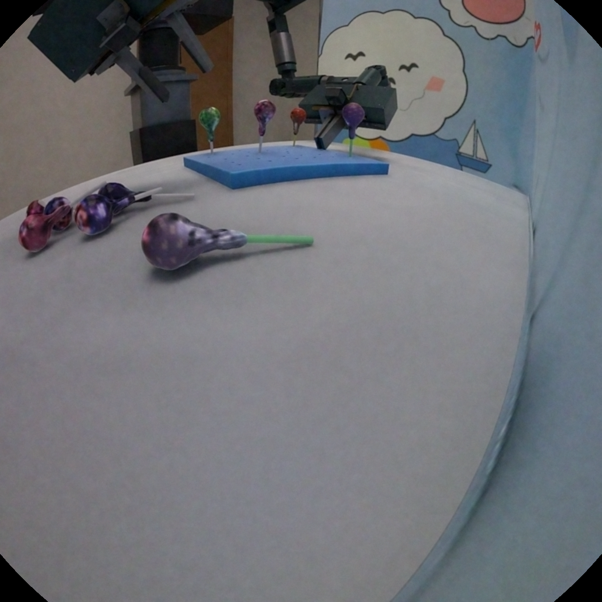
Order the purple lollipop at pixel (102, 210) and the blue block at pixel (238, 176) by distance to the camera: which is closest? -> the purple lollipop
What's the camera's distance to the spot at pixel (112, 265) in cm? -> 10.9 cm
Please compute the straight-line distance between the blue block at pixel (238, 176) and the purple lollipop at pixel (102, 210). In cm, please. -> 11.1 cm
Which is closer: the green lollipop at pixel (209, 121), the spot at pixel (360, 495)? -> the spot at pixel (360, 495)
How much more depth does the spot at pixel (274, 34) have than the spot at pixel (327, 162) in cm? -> 28.0 cm
